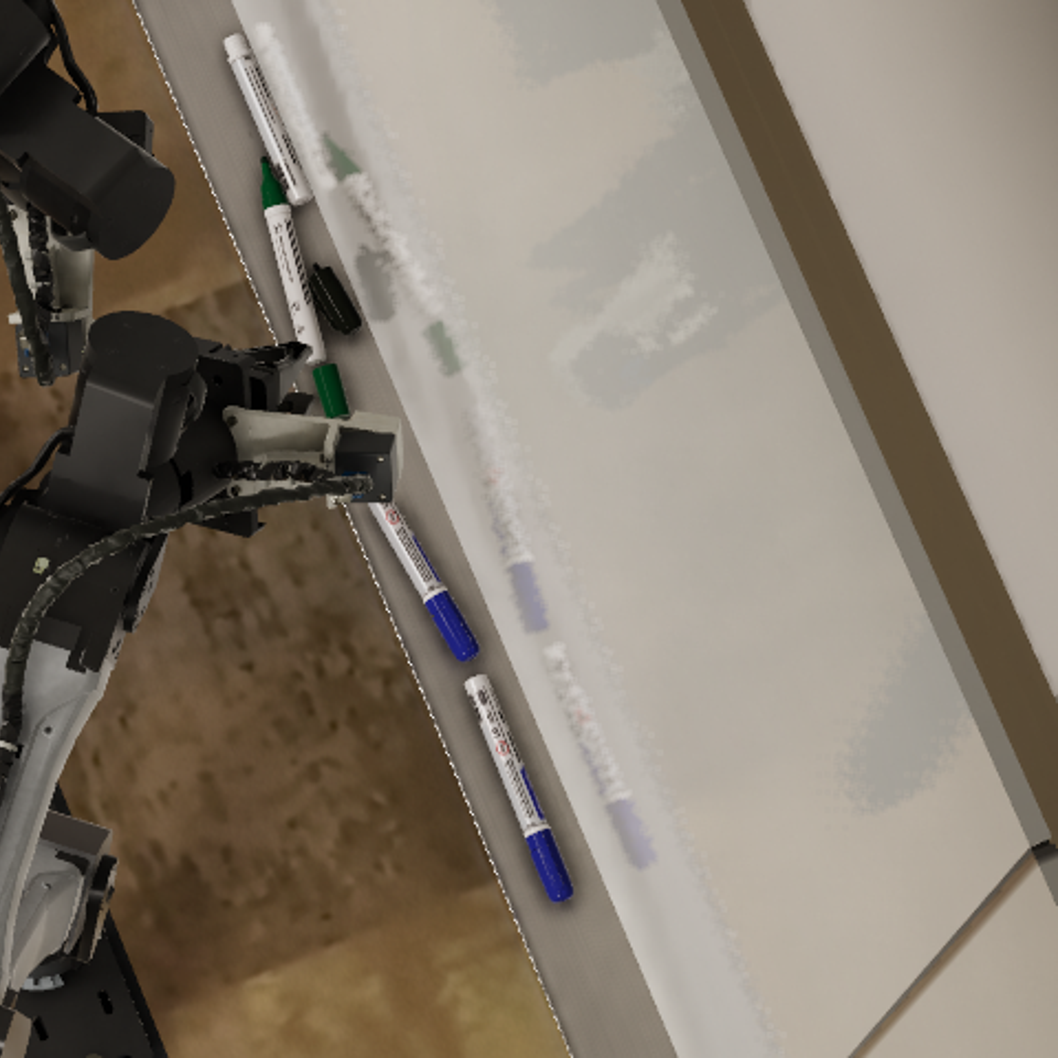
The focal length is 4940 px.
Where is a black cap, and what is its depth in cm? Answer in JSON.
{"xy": [340, 314], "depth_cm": 292.3}
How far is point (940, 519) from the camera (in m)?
1.670
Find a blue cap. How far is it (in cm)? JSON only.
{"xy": [545, 858], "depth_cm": 284.7}
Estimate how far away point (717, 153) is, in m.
1.698
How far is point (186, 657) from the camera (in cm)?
373.3
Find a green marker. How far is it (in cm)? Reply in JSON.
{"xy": [281, 239], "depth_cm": 293.4}
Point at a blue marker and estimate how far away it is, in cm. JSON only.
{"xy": [417, 571], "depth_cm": 288.8}
